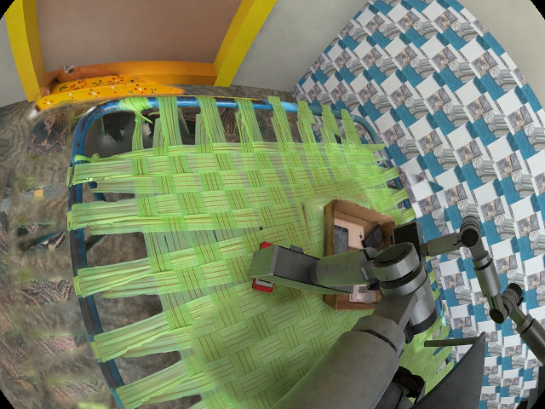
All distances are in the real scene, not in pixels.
[request] Could you work out the distance between the point at (211, 132) and the point at (172, 143)? Use a full sentence.
[reply] The estimated distance from the point at (172, 143) to the point at (211, 132) is 10.7 centimeters.
[request] quick q: the cardboard box near (347, 207) under 100 centimeters from the cam? (Y/N)
[reply] Y
[request] Along the camera's depth axis, how much farther is the point at (352, 308) than the point at (264, 408)? Use a full sentence.
[reply] The point at (352, 308) is more remote from the camera than the point at (264, 408) by 14.0 centimeters.
[request] How much farther off is the black keypad phone near (378, 233) than the point at (211, 132)? Use a full sentence.
[reply] From the viewpoint, the black keypad phone near (378, 233) is farther than the point at (211, 132) by approximately 16.6 centimeters.
[request] Tell me the distance from the viewpoint to the point at (209, 358). Use a full sentence.
[reply] The camera sees the point at (209, 358) at a depth of 36.6 centimeters.
[request] what is distance of the point at (364, 147) to the camera
Use a full sentence.
[reply] The z-distance from the camera to the point at (364, 147) is 88.2 centimeters.
[request] I want to know how far the point at (364, 147) is from the black keypad phone near (378, 233). Use a full sentence.
[reply] Measured point to point, the point at (364, 147) and the black keypad phone near (378, 233) are 37.9 centimeters apart.
[request] Where along the depth axis is the point at (375, 346), counting from the camera? Use a full sentence.
[reply] The point at (375, 346) lies at roughly 12.8 centimeters from the camera.
